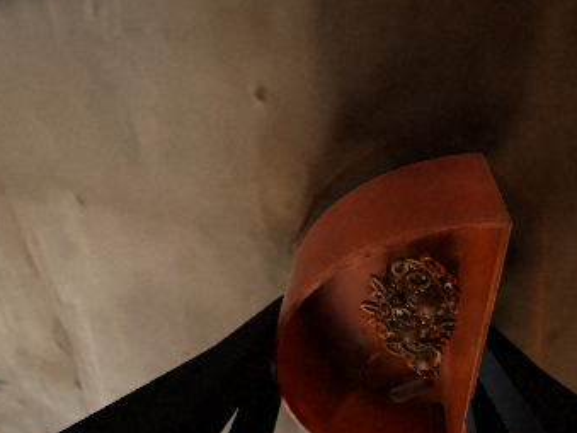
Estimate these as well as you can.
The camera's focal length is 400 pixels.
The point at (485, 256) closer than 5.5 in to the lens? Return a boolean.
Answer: True
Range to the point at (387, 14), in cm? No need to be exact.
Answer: 7 cm
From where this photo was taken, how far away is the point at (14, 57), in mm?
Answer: 101 mm
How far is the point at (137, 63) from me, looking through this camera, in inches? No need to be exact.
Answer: 4 in
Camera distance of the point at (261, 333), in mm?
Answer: 89 mm
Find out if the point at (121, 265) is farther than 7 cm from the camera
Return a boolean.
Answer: True
